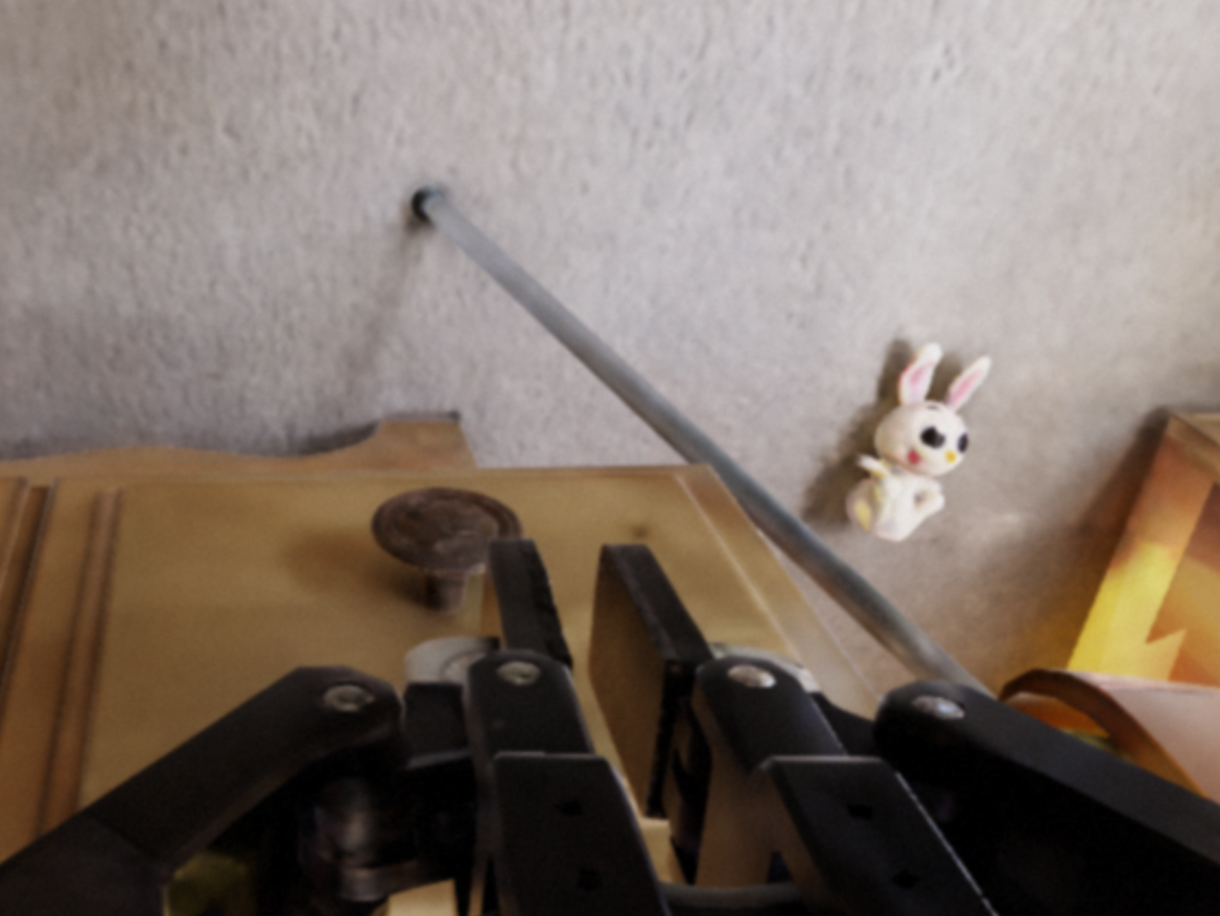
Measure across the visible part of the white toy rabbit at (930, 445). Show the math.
Real span ≈ 5.6 cm
Edge pixels: (879, 425), (961, 458)
Apparent span = sqrt((961 - 879)^2 + (458 - 425)^2) = 88 px
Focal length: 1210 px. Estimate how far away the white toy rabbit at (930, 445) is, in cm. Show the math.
Depth = focal length * real span / apparent span = 1210 * 5.6 / 88 = 77.0 cm
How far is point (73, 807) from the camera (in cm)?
20.2
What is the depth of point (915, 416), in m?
0.797
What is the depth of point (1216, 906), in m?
0.104
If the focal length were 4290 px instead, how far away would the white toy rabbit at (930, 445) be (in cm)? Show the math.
Depth = focal length * real span / apparent span = 4290 * 5.6 / 88 = 273.0 cm
